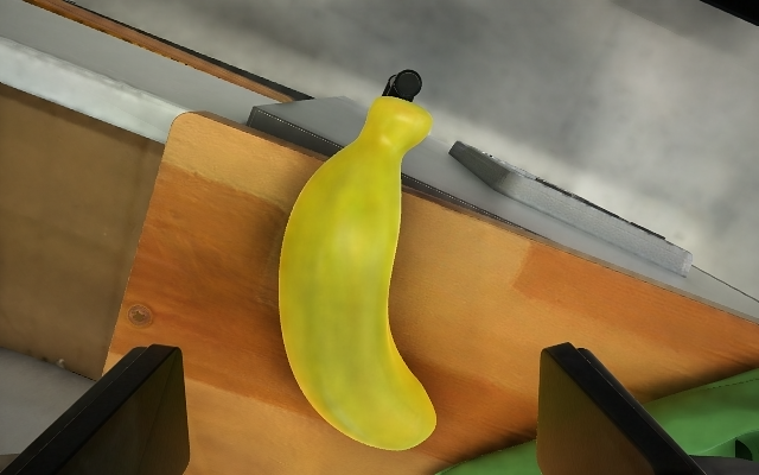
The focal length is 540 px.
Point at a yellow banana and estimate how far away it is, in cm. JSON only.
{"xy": [378, 392], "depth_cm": 13.4}
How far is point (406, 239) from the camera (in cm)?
15.5
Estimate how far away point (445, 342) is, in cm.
16.3
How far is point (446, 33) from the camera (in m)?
0.675
